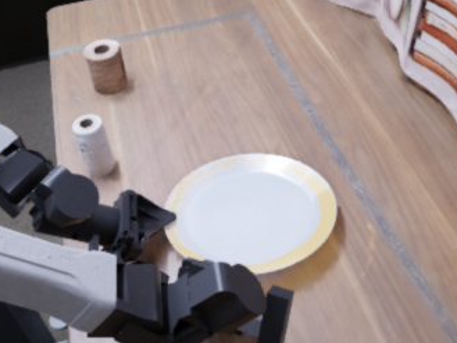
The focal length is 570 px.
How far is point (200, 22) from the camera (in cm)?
129.8
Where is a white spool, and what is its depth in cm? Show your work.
Pixel: (86, 140)
Opposite edges: (84, 115), (103, 174)
Span in pixels = sqrt((103 - 84)^2 + (174 - 115)^2) = 62 px
Real span: about 10.6 cm
Depth = focal length * real span / span in pixels = 570 * 10.6 / 62 = 97.5 cm
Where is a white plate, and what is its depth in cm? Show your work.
Pixel: (278, 214)
Opposite edges: (171, 192), (331, 230)
Span in pixels = sqrt((331 - 171)^2 + (230 - 192)^2) = 164 px
Real span: about 26.0 cm
Depth = focal length * real span / span in pixels = 570 * 26.0 / 164 = 90.4 cm
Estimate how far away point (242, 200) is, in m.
0.897
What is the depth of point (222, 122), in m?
1.046
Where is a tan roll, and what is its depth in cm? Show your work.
Pixel: (109, 71)
Opposite edges: (98, 40), (114, 94)
Span in pixels = sqrt((114 - 98)^2 + (94 - 40)^2) = 56 px
Real span: about 10.9 cm
Depth = focal length * real span / span in pixels = 570 * 10.9 / 56 = 110.9 cm
